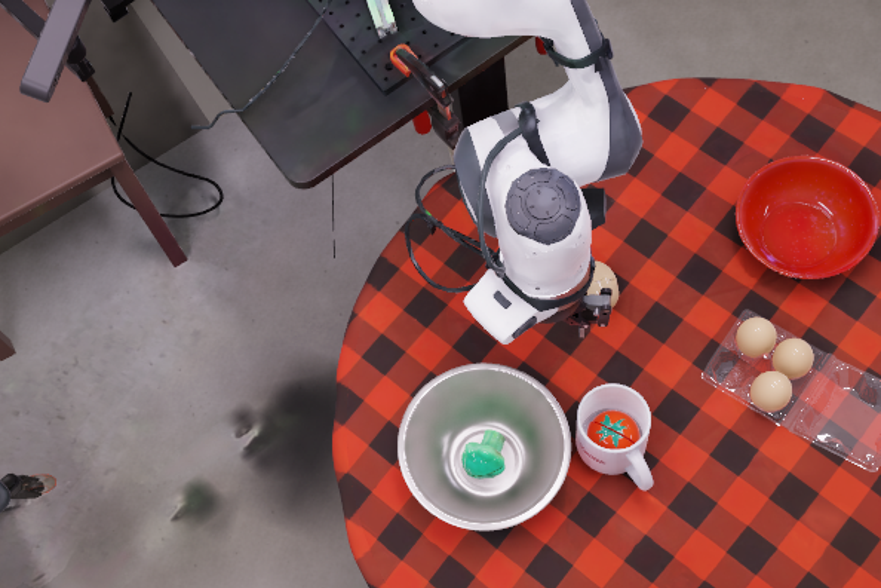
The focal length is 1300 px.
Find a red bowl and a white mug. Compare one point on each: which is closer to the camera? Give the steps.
Red bowl: at (810, 216), depth ~ 161.4 cm
White mug: at (635, 453), depth ~ 146.2 cm
Comparison: 146.2 < 161.4
Closer to the camera: white mug
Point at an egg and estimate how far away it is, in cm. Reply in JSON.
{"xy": [773, 388], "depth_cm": 148.2}
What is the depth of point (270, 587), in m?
2.315
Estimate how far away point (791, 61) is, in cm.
250.6
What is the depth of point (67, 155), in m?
2.178
